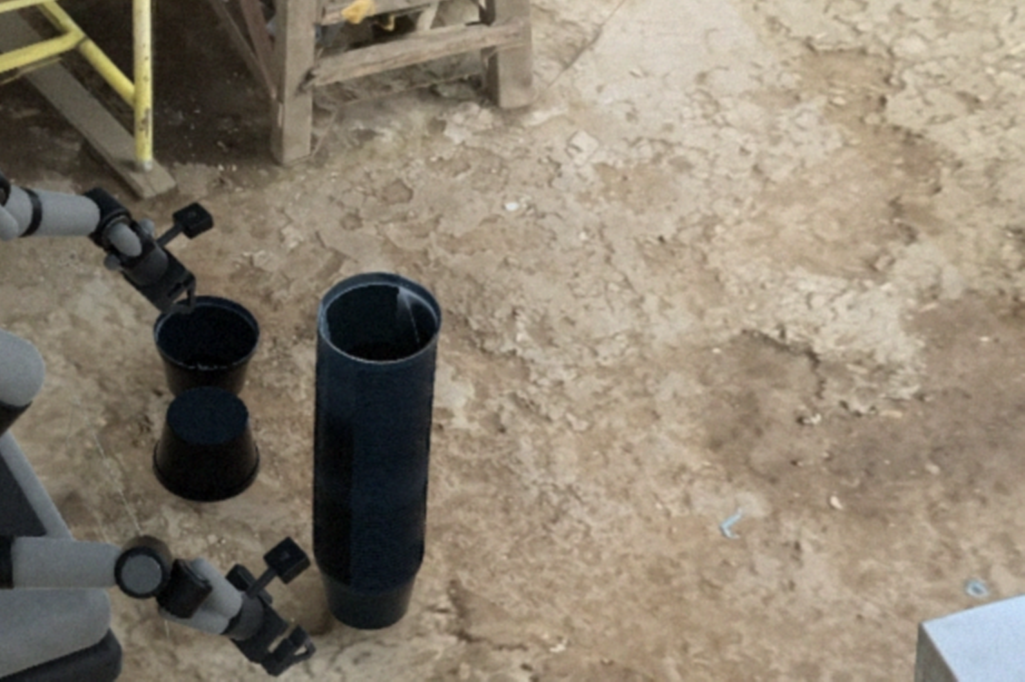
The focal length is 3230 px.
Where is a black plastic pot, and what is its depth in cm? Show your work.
Position in the image: (187, 457)
Endpoints: (205, 386), (205, 502)
Apparent size = 502 - 386 = 116 px
True size ≈ 15.6 cm
Depth = focal length * true size / apparent size = 3230 * 15.6 / 116 = 434.4 cm
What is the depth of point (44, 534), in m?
3.99
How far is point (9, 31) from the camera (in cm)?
498.9
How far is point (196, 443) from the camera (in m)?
4.28
